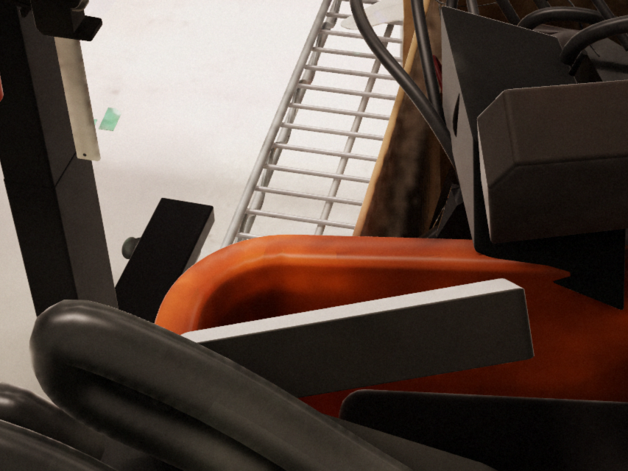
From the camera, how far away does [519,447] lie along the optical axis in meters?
0.419

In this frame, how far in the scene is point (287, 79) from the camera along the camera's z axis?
2.097m

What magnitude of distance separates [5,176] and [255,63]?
0.882m

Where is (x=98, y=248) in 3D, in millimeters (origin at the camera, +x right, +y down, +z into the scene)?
(-216, 13, 1420)

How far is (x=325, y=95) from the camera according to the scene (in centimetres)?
206.8

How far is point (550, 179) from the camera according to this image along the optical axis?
15.27 inches

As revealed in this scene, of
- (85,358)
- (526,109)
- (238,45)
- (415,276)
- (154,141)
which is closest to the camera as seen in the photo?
(85,358)

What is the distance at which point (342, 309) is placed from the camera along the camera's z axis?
1.309 feet

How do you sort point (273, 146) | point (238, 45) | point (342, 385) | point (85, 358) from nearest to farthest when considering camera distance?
point (85, 358), point (342, 385), point (273, 146), point (238, 45)

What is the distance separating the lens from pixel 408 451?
312mm

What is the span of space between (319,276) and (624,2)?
25.4cm

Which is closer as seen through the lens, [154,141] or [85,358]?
[85,358]

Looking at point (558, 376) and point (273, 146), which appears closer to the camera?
point (558, 376)

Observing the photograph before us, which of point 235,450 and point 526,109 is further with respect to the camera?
point 526,109

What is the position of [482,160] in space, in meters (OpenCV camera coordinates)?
(0.048, -0.021, 0.400)

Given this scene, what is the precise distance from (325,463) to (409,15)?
42.1 cm

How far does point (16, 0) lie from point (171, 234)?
28.26 inches

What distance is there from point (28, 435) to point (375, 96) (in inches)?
24.24

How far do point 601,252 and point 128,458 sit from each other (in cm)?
19.3

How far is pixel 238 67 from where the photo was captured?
212.2 centimetres

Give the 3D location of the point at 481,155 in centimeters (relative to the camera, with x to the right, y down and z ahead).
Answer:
(4.8, -2.3, 40.1)

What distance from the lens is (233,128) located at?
201.7cm

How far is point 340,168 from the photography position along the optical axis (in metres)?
0.834
